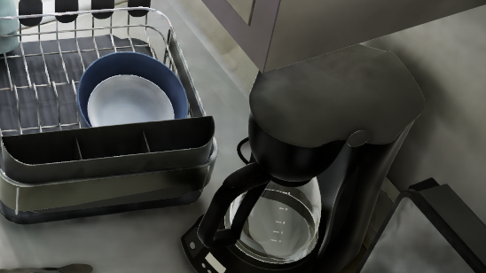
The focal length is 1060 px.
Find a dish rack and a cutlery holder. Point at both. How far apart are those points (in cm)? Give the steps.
Dish rack: at (113, 183), depth: about 148.7 cm
Cutlery holder: at (77, 152), depth: about 148.0 cm
Difference in the image plane: about 6.7 cm
Depth difference = 148.7 - 148.0 = 0.7 cm
Straight-line distance = sqrt(difference in the image plane^2 + depth difference^2) = sqrt(6.7^2 + 0.7^2) = 6.7 cm
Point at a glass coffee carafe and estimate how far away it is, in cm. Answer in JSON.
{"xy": [262, 210], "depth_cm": 144.7}
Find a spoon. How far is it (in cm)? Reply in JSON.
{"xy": [77, 269], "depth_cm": 150.2}
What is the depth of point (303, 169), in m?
1.346
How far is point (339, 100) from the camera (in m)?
1.332
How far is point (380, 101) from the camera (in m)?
1.339
